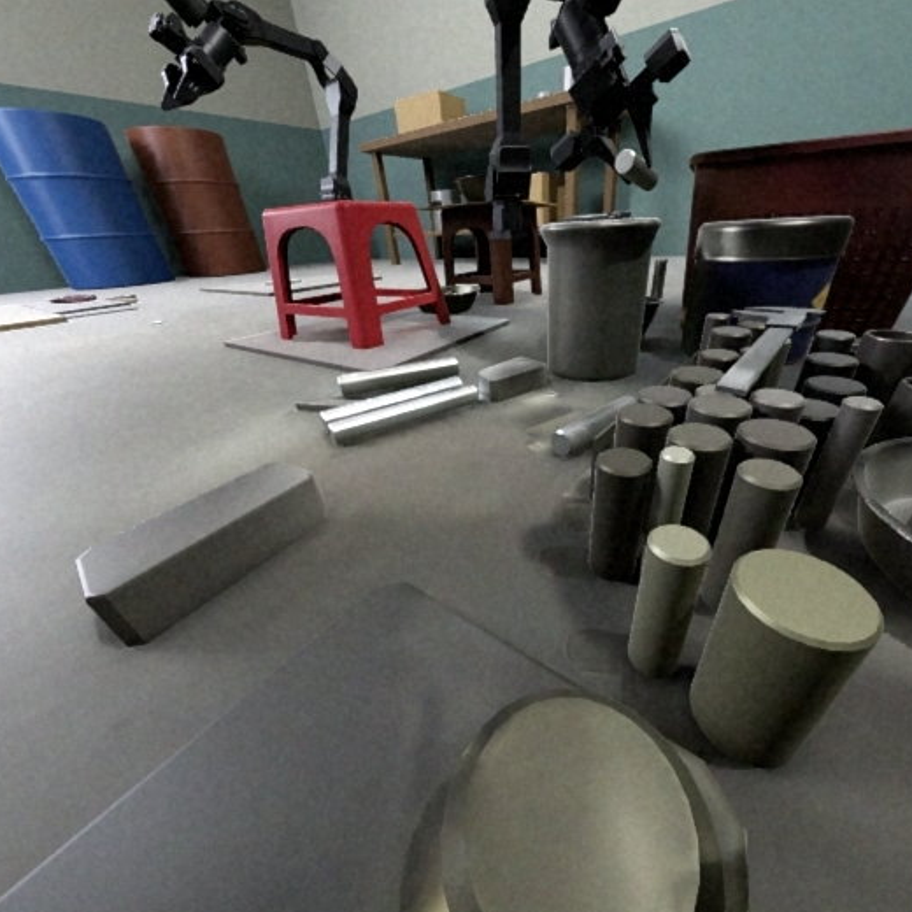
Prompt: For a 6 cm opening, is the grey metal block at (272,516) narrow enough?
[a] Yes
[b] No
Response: b

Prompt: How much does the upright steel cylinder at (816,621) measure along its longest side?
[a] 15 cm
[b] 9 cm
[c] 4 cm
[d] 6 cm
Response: b

